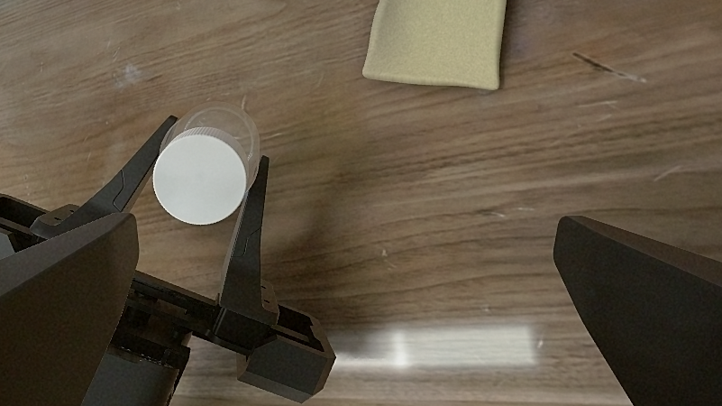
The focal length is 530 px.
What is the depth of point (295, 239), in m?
0.34
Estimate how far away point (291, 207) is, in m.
0.34
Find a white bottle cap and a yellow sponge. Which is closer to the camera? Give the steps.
White bottle cap: at (186, 179), depth ≈ 20.9 cm
Yellow sponge: at (427, 31), depth ≈ 32.0 cm
Compare the depths: 20.9 < 32.0
Closer: white bottle cap
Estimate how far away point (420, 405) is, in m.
0.29
